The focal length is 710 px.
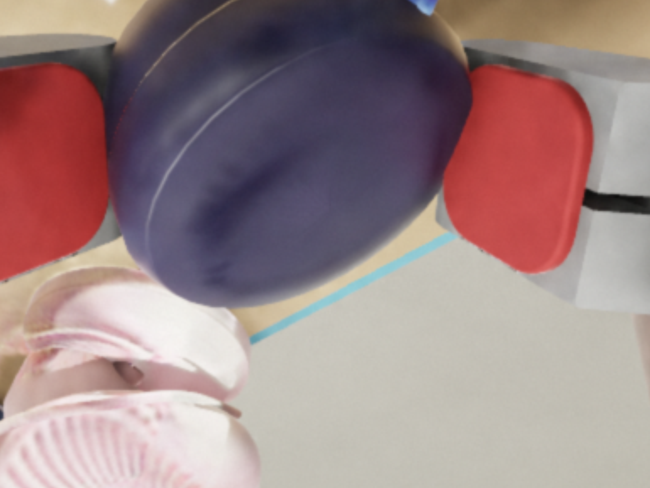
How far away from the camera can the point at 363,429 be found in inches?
72.64

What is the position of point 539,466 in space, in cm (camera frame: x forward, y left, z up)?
(185.5, -53.6, -56.0)

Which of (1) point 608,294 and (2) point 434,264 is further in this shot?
(2) point 434,264

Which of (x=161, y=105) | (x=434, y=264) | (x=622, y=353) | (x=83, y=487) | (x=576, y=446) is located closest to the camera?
(x=161, y=105)

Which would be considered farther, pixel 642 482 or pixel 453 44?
pixel 642 482

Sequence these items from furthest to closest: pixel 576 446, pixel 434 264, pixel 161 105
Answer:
pixel 576 446
pixel 434 264
pixel 161 105

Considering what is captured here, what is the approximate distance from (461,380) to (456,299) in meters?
0.280

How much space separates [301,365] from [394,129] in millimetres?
1594

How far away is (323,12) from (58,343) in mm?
241

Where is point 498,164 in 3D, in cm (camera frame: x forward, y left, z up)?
(11.9, -2.8, 1.3)

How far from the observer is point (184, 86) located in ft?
0.314

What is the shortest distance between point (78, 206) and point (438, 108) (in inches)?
2.36

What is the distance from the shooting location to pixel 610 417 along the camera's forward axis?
1.658 metres

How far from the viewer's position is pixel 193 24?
0.334 ft

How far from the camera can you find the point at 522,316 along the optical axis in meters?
1.448

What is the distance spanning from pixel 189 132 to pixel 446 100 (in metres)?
0.043

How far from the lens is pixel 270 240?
0.119m

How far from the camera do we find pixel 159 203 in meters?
0.103

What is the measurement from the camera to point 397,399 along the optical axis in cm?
172.2

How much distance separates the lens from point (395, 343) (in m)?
1.566

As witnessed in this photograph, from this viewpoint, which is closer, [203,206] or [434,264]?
[203,206]

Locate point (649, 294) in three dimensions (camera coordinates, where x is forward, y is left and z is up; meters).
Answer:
(0.110, -0.048, -0.007)

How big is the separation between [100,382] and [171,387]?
0.033 m
